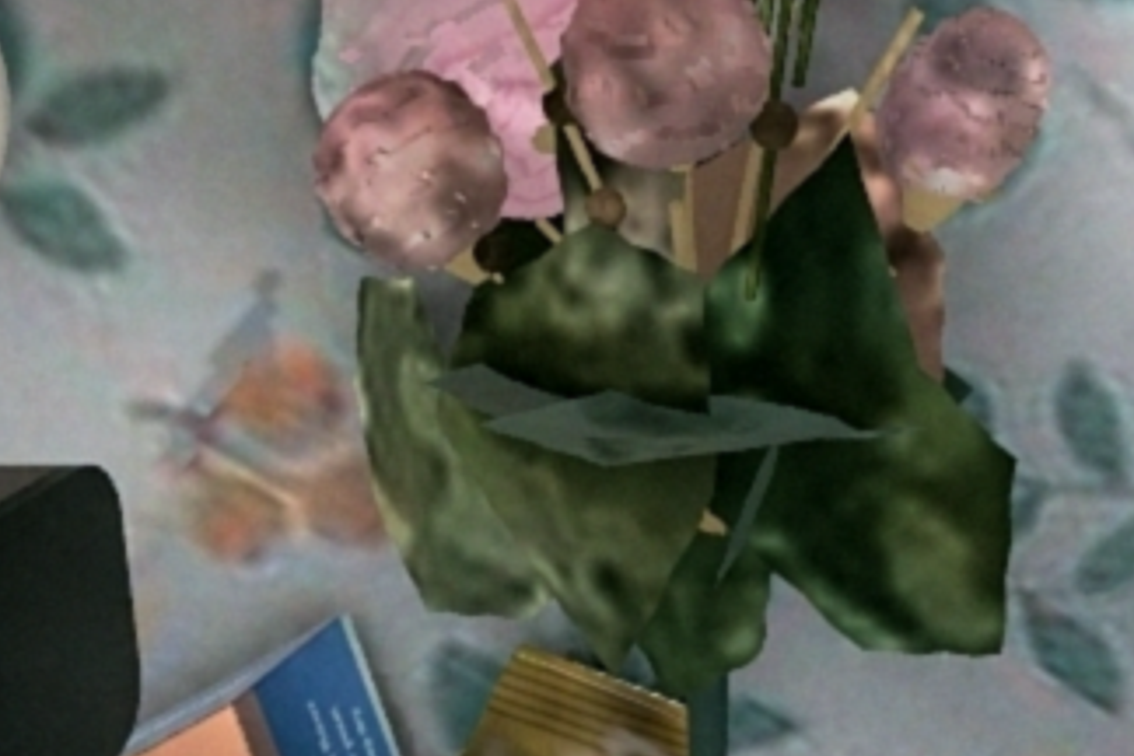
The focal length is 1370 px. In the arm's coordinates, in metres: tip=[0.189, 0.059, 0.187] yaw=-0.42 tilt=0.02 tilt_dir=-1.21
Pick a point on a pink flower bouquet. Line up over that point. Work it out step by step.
Pink flower bouquet: pixel (628, 379)
Going straight down, the gripper lands at: (733, 314)
Error right in the picture: about -0.015 m
Error up in the picture: about -0.009 m
Picture right, in the arm's axes = (cos(yaw), sin(yaw)) = (cos(-0.42), sin(-0.42)) = (0.913, -0.408)
Picture up, in the arm's axes = (-sin(yaw), cos(yaw)) = (0.408, 0.913)
Move = error right * picture right + error up * picture up = -0.015 * (0.913, -0.408) + (-0.009) * (0.408, 0.913) = (-0.017, -0.002) m
Target = tip + move = (0.189, 0.059) + (-0.017, -0.002) = (0.172, 0.057) m
Length of the move = sqrt((-0.017)^2 + (-0.002)^2) = 0.017 m
Lined up before moving (within 0.02 m)? 0.017 < 0.02, so yes
